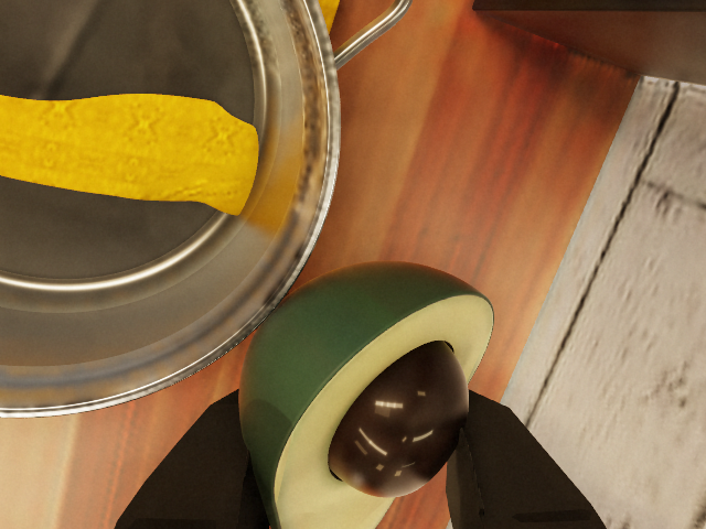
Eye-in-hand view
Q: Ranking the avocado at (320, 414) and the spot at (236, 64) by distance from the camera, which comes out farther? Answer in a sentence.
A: Of the avocado at (320, 414) and the spot at (236, 64), the camera is farther from the spot at (236, 64).
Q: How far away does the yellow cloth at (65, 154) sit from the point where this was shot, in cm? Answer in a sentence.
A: Seen from the camera, the yellow cloth at (65, 154) lies at a depth of 12.1 centimetres.
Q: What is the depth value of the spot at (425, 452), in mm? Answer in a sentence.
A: The z-distance from the camera to the spot at (425, 452) is 104 millimetres.
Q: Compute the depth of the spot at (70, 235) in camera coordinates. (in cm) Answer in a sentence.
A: From the viewpoint of this photo, the spot at (70, 235) is 12.8 centimetres away.
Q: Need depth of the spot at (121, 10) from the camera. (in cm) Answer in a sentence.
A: The z-distance from the camera to the spot at (121, 10) is 11.4 centimetres.
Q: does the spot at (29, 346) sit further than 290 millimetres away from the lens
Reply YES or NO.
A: NO
